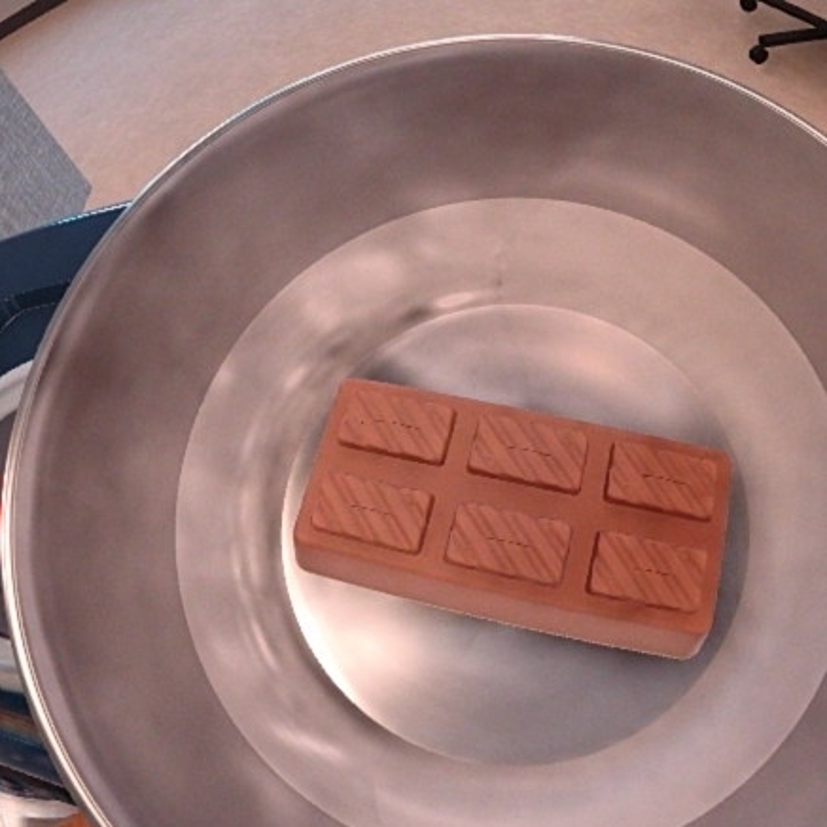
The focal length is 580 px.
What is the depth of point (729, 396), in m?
0.093
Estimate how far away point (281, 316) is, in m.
0.097
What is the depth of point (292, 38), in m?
1.417
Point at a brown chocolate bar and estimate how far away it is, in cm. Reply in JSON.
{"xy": [606, 563], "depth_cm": 7.6}
